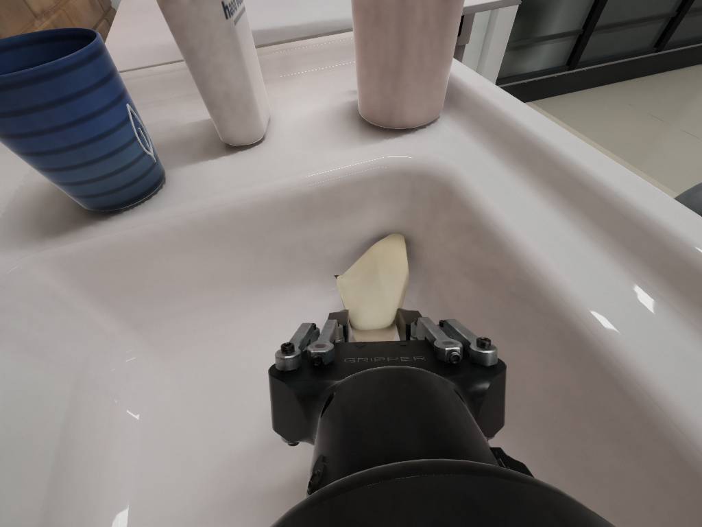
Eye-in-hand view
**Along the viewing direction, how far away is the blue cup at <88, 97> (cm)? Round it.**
around 17 cm

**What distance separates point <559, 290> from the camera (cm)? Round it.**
around 16 cm

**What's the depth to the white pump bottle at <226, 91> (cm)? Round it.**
around 22 cm

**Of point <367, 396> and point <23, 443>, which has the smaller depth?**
point <367, 396>

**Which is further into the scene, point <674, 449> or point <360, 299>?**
point <360, 299>

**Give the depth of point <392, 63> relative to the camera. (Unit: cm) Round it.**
around 22 cm

